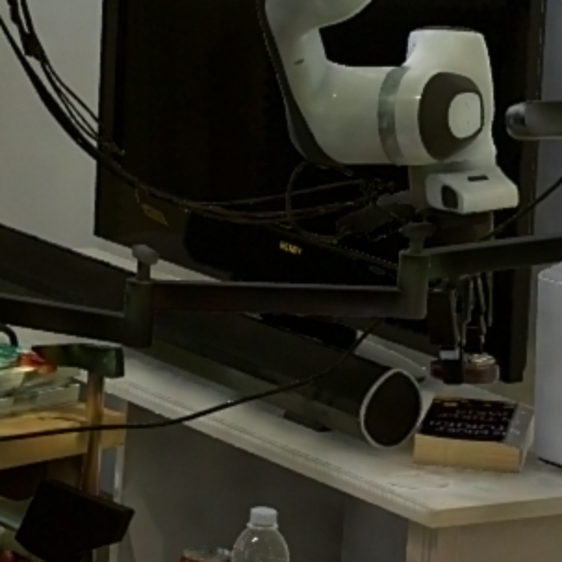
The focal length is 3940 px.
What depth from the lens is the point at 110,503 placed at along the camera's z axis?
3502 mm

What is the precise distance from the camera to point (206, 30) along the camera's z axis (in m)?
4.467

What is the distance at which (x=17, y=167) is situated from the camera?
5.262 metres

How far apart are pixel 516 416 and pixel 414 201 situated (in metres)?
0.246

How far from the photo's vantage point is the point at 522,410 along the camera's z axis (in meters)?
4.021

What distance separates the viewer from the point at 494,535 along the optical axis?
12.420ft

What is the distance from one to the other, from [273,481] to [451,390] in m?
0.254

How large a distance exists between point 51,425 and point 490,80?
0.687 m

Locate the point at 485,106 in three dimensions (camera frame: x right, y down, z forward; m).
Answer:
(0.202, -0.173, 3.912)

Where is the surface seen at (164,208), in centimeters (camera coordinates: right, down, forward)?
(-13.5, -8.4, 455.6)

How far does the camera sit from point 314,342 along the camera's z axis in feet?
13.224

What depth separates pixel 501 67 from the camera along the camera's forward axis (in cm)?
404.8

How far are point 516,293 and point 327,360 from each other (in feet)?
0.715

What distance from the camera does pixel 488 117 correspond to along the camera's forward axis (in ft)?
12.861

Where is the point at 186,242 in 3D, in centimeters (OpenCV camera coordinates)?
(-10.9, -4.5, 452.5)

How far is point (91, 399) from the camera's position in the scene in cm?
350.9
